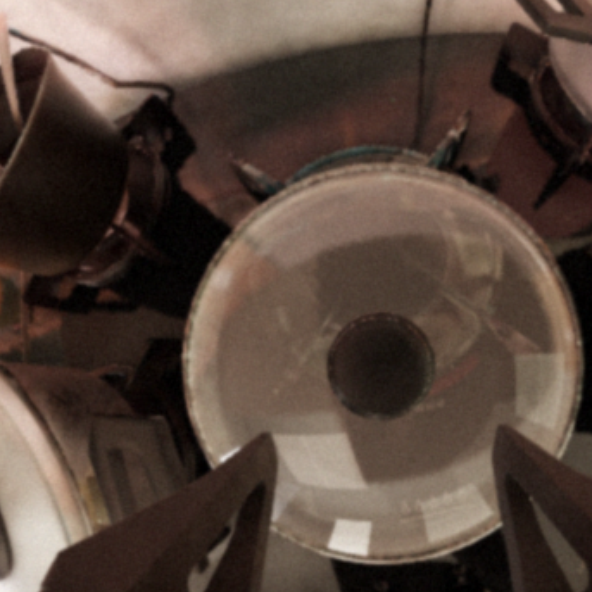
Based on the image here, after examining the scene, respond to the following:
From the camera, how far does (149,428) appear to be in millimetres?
143

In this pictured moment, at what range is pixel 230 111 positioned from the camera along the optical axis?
33.9 cm

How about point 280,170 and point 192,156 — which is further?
point 192,156

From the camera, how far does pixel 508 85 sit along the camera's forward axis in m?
0.285

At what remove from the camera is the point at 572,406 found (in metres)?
0.162

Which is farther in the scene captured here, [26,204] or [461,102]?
[461,102]

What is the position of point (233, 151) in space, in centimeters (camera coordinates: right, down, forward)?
(-6.0, -13.0, 32.8)

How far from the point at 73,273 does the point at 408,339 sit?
321mm

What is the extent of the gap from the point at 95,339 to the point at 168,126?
212 mm

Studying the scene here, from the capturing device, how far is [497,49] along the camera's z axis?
0.294m

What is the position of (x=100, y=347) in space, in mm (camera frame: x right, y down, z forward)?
(-184, 45, 326)

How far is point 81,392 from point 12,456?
69mm

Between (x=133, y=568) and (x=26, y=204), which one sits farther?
(x=26, y=204)

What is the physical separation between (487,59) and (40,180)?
0.388 meters

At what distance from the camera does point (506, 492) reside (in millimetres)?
83

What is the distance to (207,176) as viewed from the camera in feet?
1.080

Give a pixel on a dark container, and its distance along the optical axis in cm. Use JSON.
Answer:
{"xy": [31, 199], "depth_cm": 19.1}

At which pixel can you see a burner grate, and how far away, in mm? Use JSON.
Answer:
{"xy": [261, 178], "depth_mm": 258}

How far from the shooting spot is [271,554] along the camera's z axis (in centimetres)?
26.2
